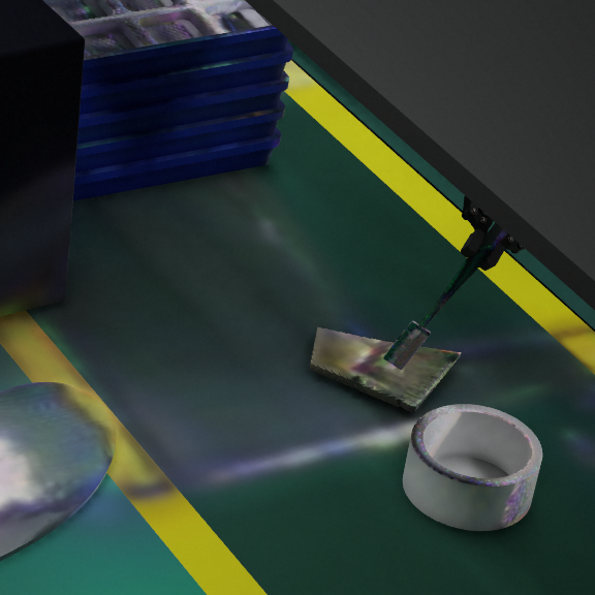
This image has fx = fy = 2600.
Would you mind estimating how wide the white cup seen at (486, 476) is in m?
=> around 0.10 m
